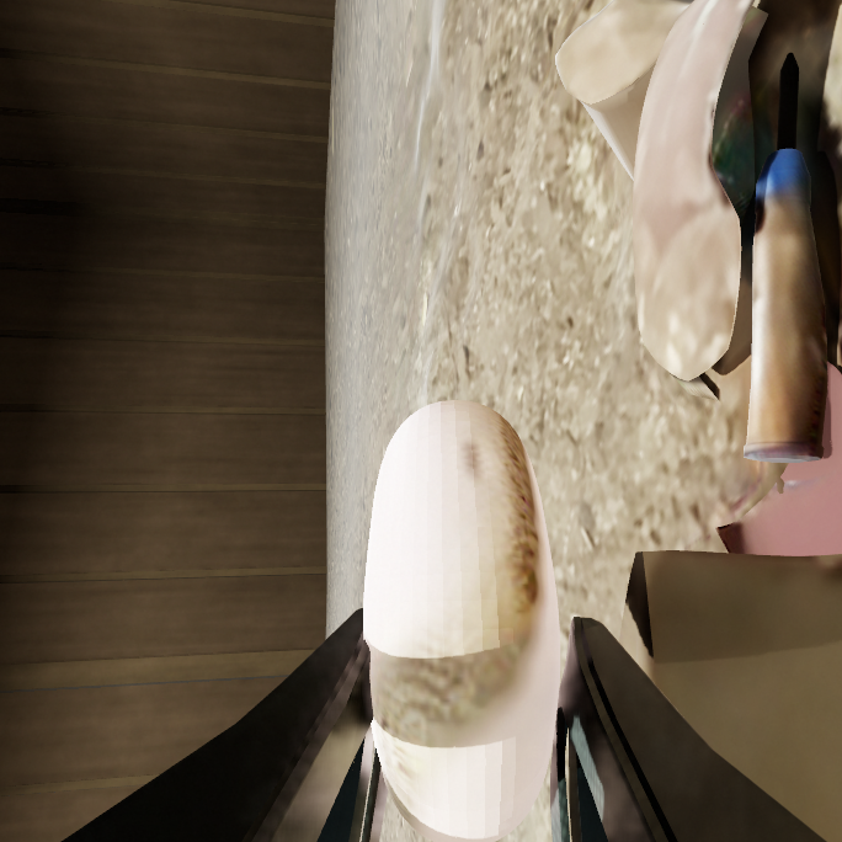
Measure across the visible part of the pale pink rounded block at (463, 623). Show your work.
True size ≈ 2.4 cm
Opposite edges: (363, 623), (558, 623)
Size in the image = 558 - 363 = 195 px
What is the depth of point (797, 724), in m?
0.147
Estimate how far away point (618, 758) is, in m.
0.063
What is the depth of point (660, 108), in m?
0.262
